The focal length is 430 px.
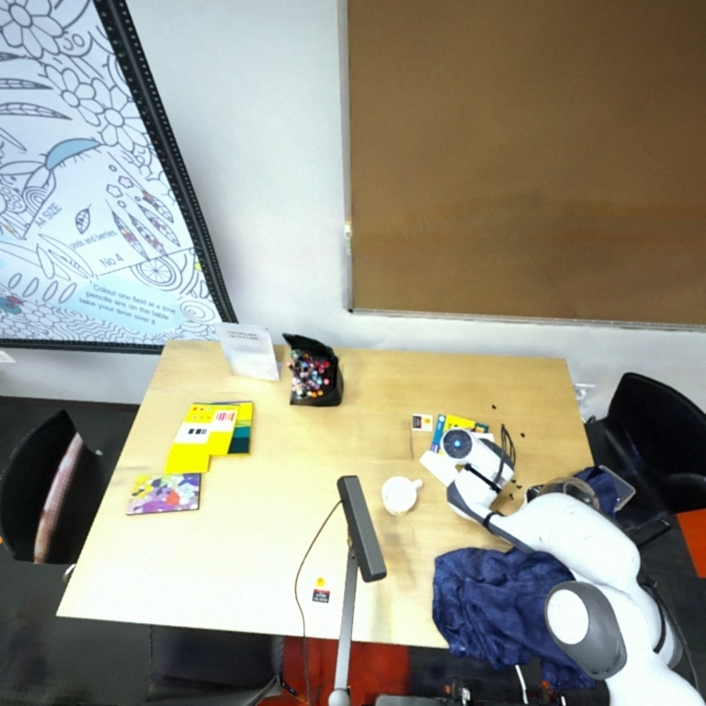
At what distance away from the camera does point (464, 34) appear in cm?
80.9

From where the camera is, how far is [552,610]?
64.1cm

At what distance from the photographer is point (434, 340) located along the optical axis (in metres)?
1.601

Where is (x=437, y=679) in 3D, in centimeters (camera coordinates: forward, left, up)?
(161.5, -31.9, -123.9)

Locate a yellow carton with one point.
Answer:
[194, 449]

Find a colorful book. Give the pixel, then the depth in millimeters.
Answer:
[147,494], 1275 millimeters

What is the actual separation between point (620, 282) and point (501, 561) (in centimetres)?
88.0

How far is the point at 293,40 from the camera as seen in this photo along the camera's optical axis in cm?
85.0

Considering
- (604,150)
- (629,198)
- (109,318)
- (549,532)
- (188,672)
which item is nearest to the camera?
(549,532)

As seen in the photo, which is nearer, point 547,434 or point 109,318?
point 547,434

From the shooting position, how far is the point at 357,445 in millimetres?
1379

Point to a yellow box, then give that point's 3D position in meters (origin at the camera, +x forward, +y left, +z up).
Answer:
(237, 448), at (1.355, 0.367, -0.303)

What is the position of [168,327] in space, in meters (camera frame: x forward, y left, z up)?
(1.643, 0.711, 0.097)

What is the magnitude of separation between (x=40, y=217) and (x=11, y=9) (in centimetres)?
57.5

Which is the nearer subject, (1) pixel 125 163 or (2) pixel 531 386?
(1) pixel 125 163

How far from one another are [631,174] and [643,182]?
41 millimetres

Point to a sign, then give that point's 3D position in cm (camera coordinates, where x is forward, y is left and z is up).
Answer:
[238, 343], at (138.9, 37.3, 3.1)

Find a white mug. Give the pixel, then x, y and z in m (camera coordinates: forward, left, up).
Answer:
(394,499), at (1.271, -0.125, -0.437)

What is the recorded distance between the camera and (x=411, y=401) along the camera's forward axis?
1.471 metres

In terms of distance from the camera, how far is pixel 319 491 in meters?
1.294

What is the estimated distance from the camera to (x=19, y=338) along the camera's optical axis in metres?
1.760

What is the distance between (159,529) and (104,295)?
0.828 metres
